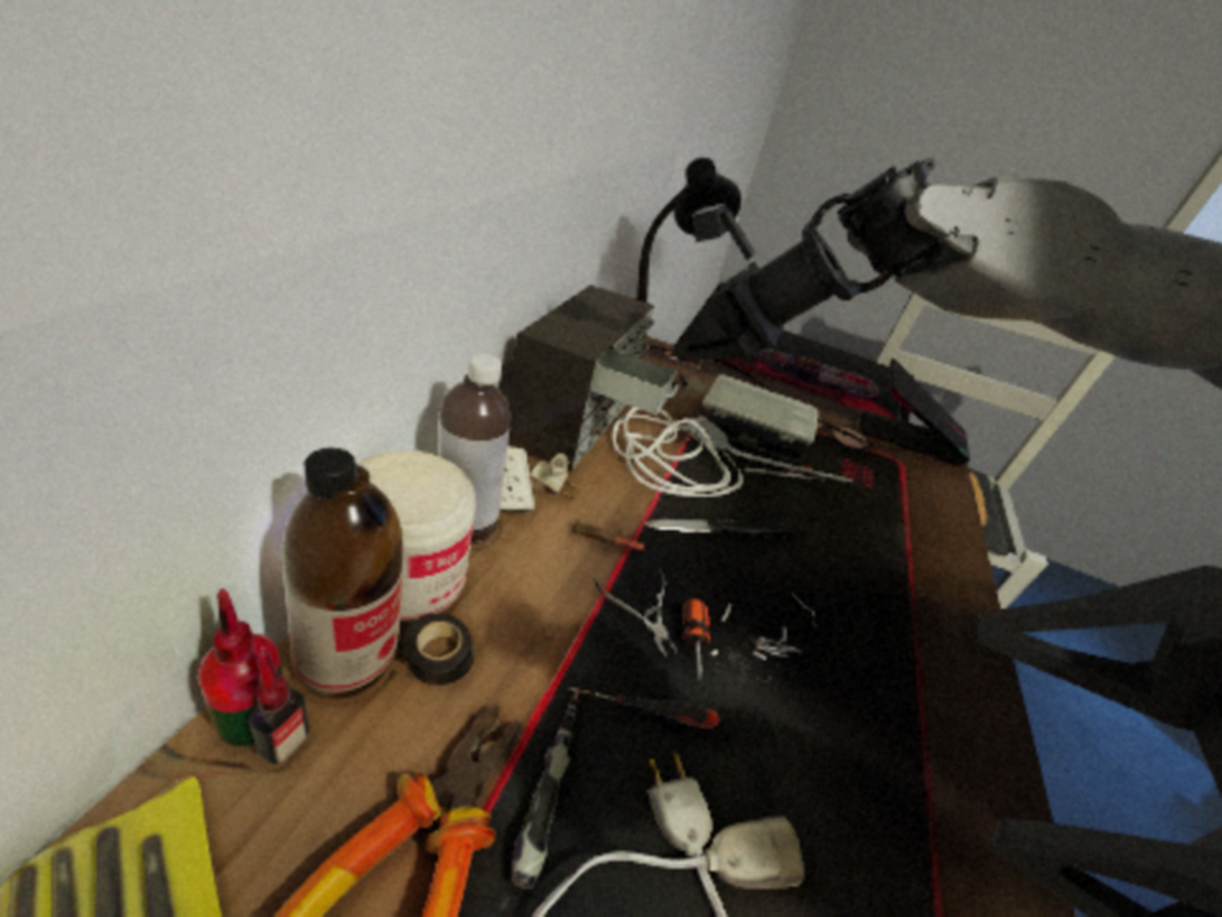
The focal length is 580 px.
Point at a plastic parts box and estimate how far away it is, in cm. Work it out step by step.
Location: (798, 434)
Opposite edges: (707, 394), (814, 432)
Size in pixels = √((814 − 707)² + (432 − 394)²) = 114 px
Real size ≈ 15.4 cm
Depth = focal length × real size ÷ size in pixels = 580 × 15.4 ÷ 114 = 78.4 cm
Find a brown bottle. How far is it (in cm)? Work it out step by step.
Location: (339, 589)
Opposite edges: (285, 582), (401, 582)
Size in pixels = 401 − 285 = 116 px
Real size ≈ 7.4 cm
Depth = focal length × real size ÷ size in pixels = 580 × 7.4 ÷ 116 = 37.0 cm
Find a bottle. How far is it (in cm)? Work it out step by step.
Location: (479, 449)
Opposite edges: (437, 449), (506, 449)
Size in pixels = 506 − 437 = 69 px
Real size ≈ 6.3 cm
Depth = focal length × real size ÷ size in pixels = 580 × 6.3 ÷ 69 = 53.0 cm
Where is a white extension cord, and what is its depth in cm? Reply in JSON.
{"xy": [762, 854], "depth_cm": 37.9}
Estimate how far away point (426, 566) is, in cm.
47.2
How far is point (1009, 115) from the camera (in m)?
1.579
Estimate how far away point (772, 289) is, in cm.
51.7
